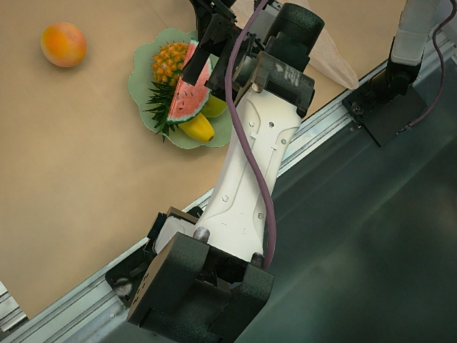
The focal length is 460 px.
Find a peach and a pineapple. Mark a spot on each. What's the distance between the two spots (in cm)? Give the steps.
Peach: pixel (59, 38), depth ≈ 76.8 cm
Pineapple: pixel (170, 57), depth ≈ 79.8 cm
Gap across the image ≈ 18.4 cm
Depth gap = 79.8 − 76.8 = 3.0 cm
Distance = √(gap across the image² + depth gap²) = √(18.4² + 3.0²) = 18.6 cm
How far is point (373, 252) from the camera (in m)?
0.923
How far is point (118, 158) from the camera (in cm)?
81.9
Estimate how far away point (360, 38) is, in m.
1.078
